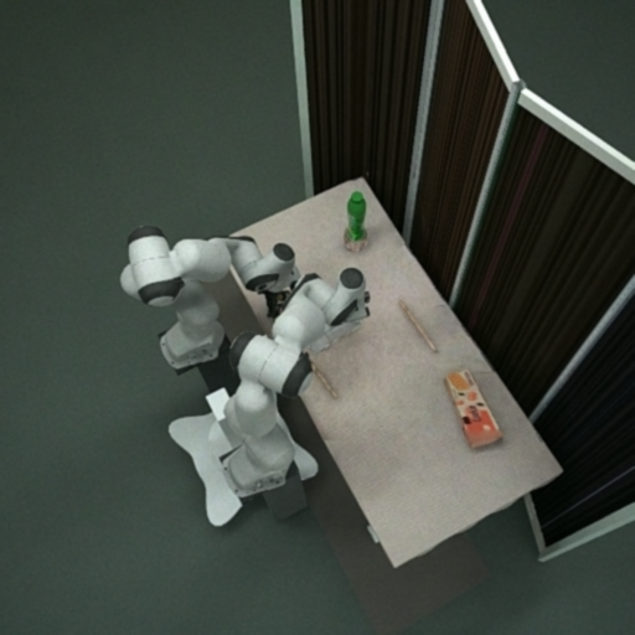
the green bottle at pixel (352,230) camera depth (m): 2.6
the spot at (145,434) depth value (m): 3.1
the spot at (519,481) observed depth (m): 2.3
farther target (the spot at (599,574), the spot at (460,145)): spot at (599,574)
